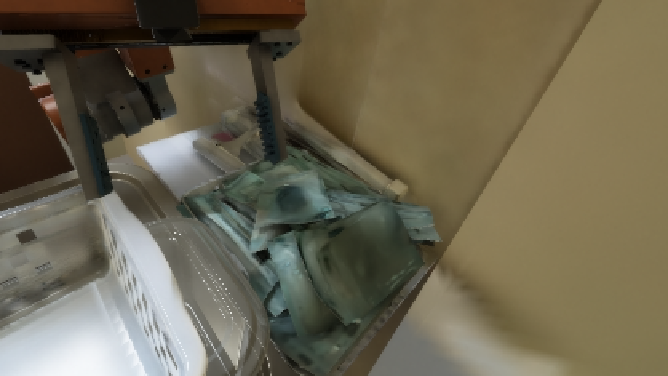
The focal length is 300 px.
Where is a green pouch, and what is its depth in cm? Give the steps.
Location: (357, 280)
Opposite edges: (340, 220), (381, 300)
Size in the image = sqrt((381 - 340)**2 + (300 - 220)**2) = 90 px
True size ~ 9.9 cm
Distance = focal length * true size / size in the image = 300 * 9.9 / 90 = 33.0 cm
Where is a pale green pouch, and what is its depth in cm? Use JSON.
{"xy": [301, 288], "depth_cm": 32.2}
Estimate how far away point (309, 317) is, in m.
0.311
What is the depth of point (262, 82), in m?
0.187
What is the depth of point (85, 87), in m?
0.301
